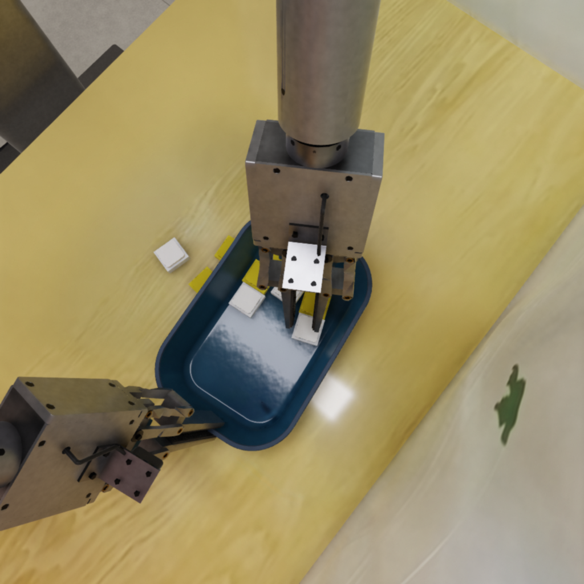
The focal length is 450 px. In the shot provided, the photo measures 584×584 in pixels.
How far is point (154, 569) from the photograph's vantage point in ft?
1.573

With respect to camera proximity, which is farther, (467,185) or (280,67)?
(467,185)

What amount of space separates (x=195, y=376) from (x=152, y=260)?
0.153m

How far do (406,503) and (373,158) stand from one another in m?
0.265

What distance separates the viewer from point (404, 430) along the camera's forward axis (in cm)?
50.3

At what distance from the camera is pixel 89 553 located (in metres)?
0.484

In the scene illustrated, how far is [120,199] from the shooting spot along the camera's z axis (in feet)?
1.869

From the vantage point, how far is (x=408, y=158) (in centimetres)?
57.2

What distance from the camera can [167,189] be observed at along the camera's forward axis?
571 mm

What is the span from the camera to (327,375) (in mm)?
517

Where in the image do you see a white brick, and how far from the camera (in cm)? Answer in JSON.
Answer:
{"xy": [251, 300], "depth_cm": 52.0}

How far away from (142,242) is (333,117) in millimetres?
392

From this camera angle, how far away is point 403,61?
23.67 inches

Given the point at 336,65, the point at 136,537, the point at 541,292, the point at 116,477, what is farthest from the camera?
the point at 136,537

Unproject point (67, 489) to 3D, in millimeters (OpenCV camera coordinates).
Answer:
(-148, 130, 294)

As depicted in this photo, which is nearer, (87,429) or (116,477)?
(87,429)

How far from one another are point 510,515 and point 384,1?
651mm

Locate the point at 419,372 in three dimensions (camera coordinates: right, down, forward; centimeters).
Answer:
(14.7, 9.3, 51.6)
